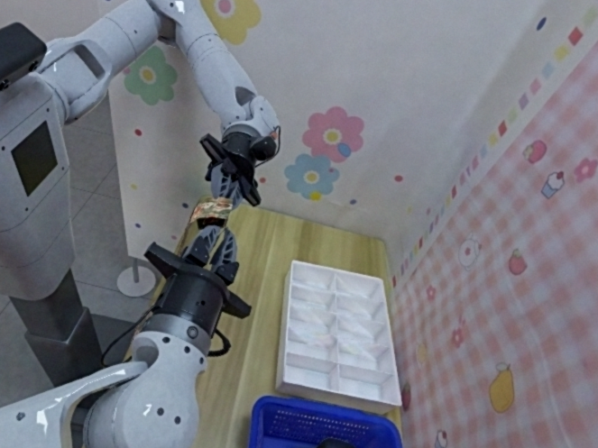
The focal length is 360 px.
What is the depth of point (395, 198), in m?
1.030
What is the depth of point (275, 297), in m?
0.934
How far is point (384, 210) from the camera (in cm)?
106.5
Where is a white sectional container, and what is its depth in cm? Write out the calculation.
Position in the image: (353, 351)
Edges: (337, 404), (349, 272)
Size in the image = sqrt((349 - 337)**2 + (404 - 272)**2) = 133 px
Physical size ~ 32.9 cm
Depth = focal length * physical size / size in the image = 360 * 32.9 / 133 = 89.1 cm
